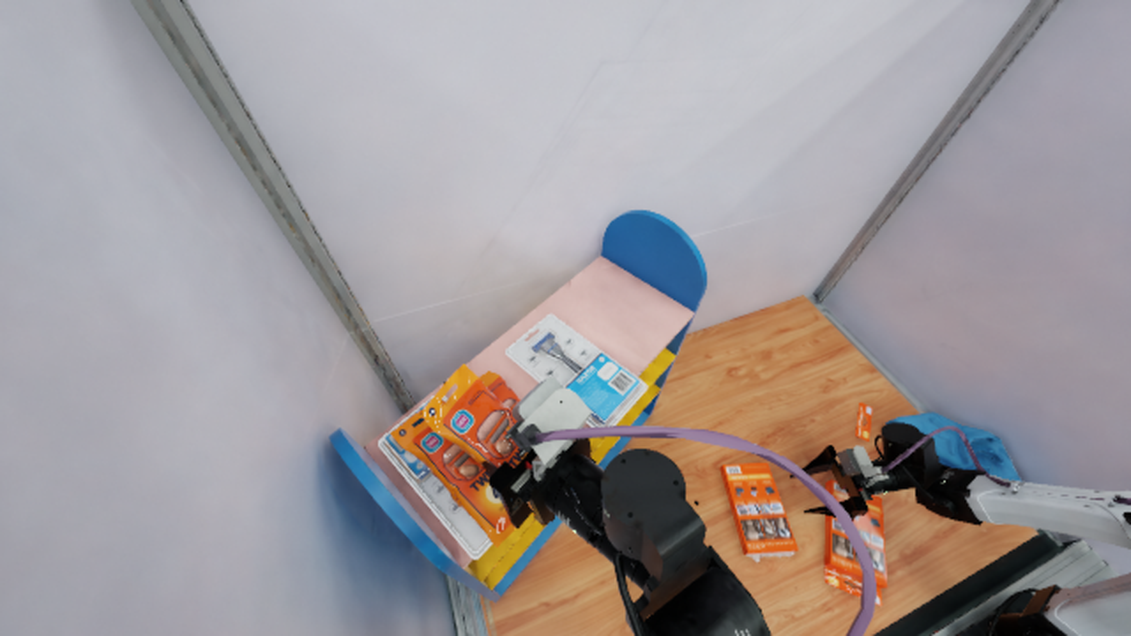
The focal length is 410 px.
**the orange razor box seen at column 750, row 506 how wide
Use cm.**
Maybe 11.0 centimeters.

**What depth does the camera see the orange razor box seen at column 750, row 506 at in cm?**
Roughly 85.1 centimeters.

